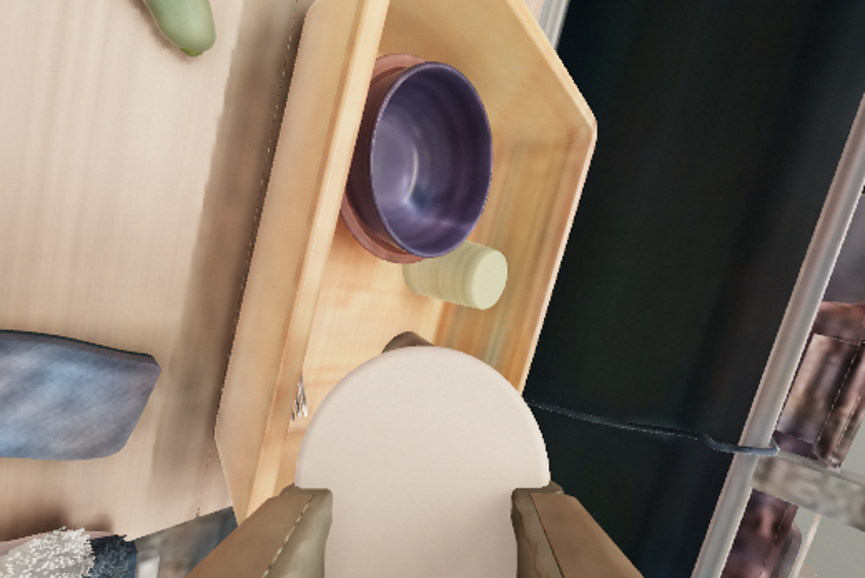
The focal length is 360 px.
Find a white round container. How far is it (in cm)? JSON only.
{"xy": [459, 425], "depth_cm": 8.2}
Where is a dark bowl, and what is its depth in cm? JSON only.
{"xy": [446, 179], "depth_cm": 35.5}
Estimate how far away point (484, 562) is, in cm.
7.4
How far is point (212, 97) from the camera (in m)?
0.237
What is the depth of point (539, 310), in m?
0.402
